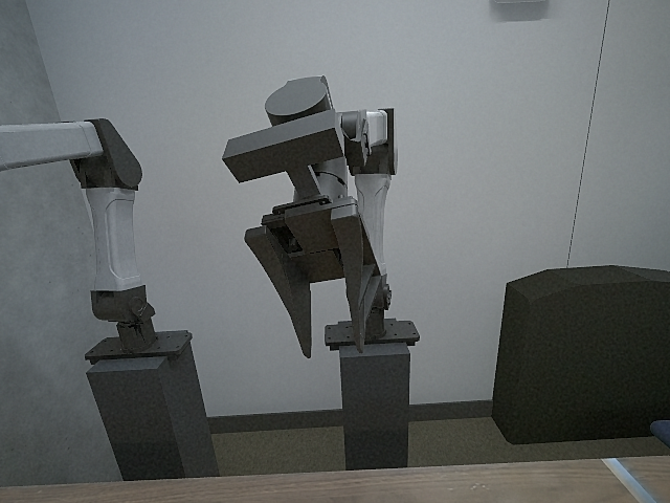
depth to the spot at pixel column 535, row 282 ... 123.5 centimeters
depth to the spot at pixel column 92, row 275 ... 118.0 centimeters
depth to the spot at pixel column 589, row 431 ... 133.9 centimeters
depth to the spot at pixel column 566, row 400 ... 128.6 centimeters
